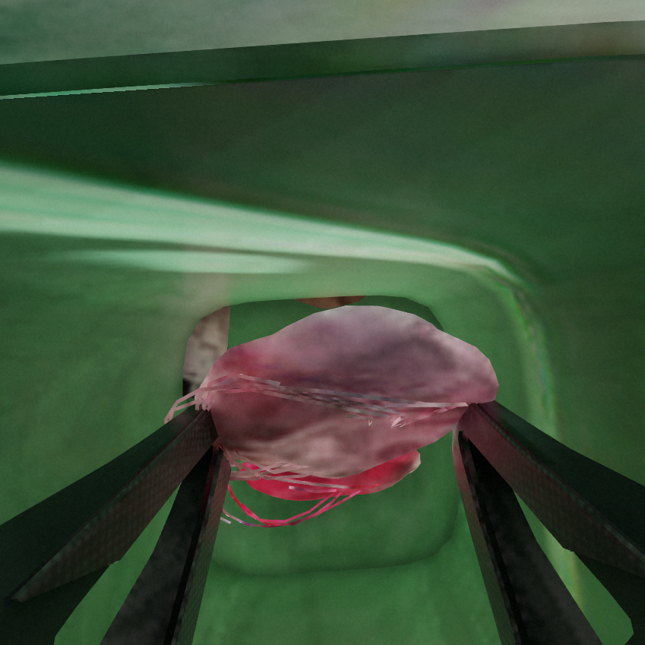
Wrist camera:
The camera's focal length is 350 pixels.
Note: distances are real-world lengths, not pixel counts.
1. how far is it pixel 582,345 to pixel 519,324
0.9 in
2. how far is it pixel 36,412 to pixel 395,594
6.1 in
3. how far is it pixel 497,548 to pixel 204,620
5.2 in
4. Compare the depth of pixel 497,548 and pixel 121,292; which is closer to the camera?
pixel 497,548
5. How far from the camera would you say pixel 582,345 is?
3.2 in
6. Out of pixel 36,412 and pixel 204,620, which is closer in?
pixel 36,412
